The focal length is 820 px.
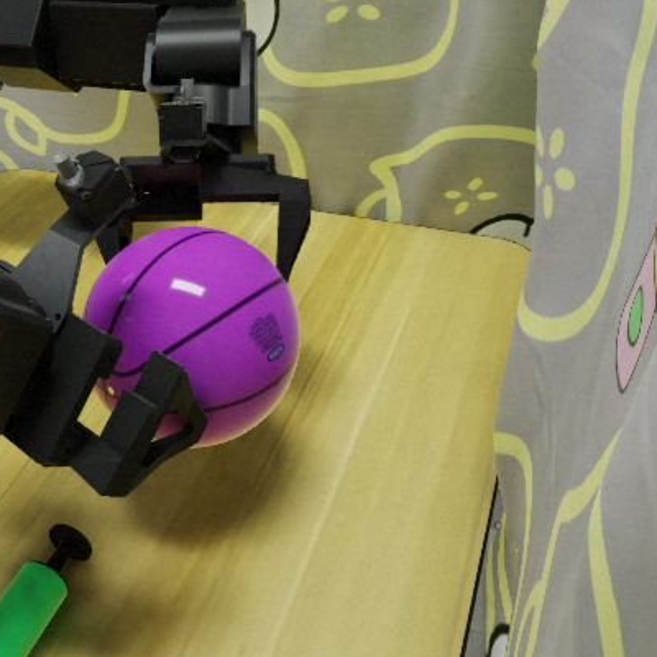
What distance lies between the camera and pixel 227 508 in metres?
0.537

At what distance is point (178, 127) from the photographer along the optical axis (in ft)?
1.471

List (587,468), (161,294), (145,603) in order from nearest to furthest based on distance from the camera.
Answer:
(587,468), (161,294), (145,603)

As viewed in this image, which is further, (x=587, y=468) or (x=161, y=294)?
(x=161, y=294)

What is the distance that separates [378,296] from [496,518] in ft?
1.441

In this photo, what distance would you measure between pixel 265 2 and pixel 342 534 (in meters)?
0.475

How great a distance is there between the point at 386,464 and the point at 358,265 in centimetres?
24.2

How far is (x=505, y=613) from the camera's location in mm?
559

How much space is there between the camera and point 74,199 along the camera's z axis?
1.228 feet

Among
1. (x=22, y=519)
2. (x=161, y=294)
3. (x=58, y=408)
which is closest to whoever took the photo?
(x=58, y=408)

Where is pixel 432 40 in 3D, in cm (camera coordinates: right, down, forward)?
(9.1, -25.5, 72.7)

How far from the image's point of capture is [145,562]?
1.647ft

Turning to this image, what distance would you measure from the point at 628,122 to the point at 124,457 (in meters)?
0.271

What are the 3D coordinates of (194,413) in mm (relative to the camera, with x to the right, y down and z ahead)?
(-70, 43, 425)

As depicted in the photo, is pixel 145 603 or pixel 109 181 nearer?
pixel 109 181

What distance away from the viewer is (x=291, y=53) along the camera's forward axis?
0.750 m

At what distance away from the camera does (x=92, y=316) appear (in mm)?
449

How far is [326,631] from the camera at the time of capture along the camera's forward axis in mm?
472

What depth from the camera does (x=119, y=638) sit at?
1.518 ft

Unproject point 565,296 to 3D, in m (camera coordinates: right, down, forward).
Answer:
(0.117, -0.017, 0.436)

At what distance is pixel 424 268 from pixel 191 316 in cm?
36.9

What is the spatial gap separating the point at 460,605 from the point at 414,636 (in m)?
0.034

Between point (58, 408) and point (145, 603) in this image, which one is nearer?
point (58, 408)
